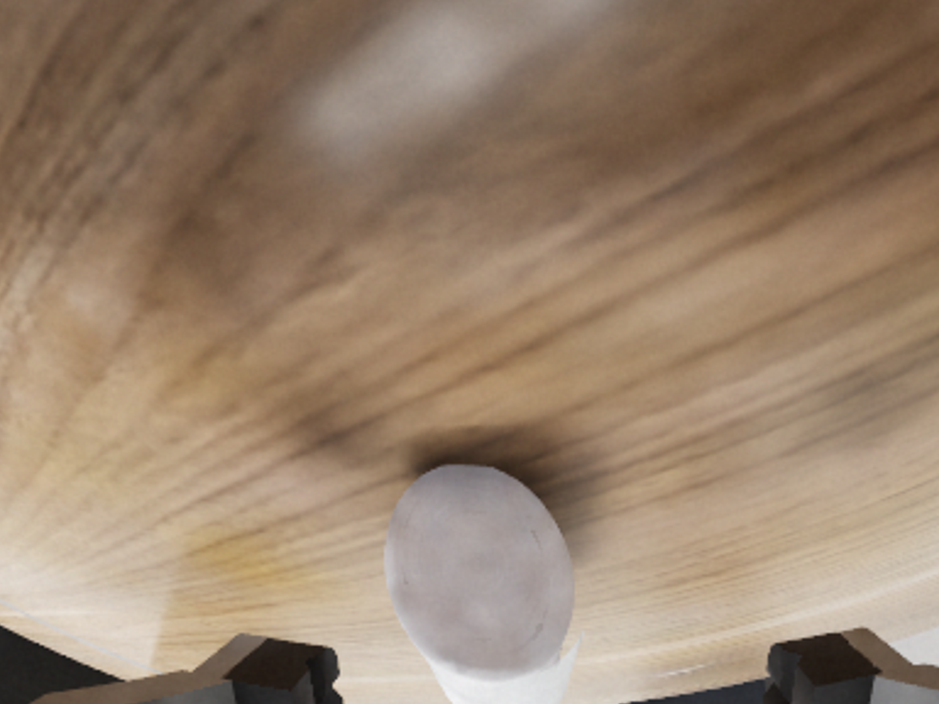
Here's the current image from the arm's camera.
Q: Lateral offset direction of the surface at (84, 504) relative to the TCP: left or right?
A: Left.
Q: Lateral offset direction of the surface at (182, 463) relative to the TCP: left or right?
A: Left.
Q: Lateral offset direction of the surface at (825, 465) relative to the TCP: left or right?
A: Right.
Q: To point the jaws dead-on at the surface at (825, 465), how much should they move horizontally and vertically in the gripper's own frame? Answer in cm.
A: Right 4.6 centimetres, up 3.1 centimetres.
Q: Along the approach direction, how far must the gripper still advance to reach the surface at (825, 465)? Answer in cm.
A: 1.4 centimetres.
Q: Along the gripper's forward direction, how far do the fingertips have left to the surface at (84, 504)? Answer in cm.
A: 3.4 centimetres.
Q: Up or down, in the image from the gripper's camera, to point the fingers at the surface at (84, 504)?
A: Up.
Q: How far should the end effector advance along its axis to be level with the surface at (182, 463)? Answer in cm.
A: 1.4 centimetres.
